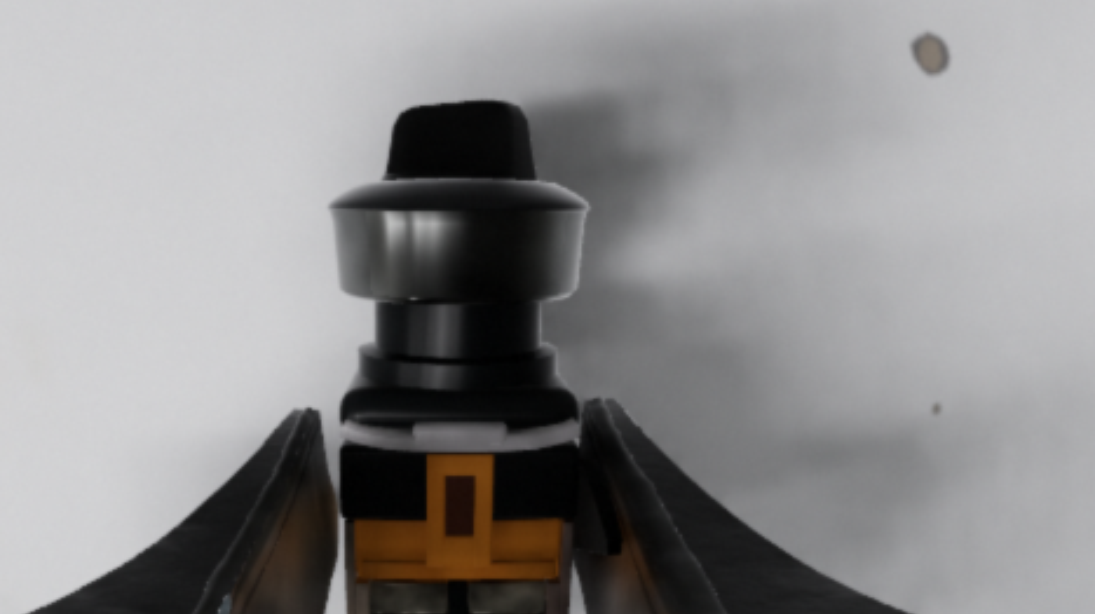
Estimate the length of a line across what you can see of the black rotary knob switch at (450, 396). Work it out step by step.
Physical size ≈ 2.7 cm
Edges: (342, 398), (574, 395)
Size in pixels = √((574 - 342)² + (398 - 395)²) = 232 px
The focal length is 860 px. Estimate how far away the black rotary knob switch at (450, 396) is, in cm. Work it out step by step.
Distance = focal length · physical size / size in pixels = 860 · 2.7 / 232 = 10.0 cm
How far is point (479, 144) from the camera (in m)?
0.102
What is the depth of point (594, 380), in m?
0.148
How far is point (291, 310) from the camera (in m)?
0.149
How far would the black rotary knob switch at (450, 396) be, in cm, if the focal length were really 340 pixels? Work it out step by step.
Distance = focal length · physical size / size in pixels = 340 · 2.7 / 232 = 4.0 cm
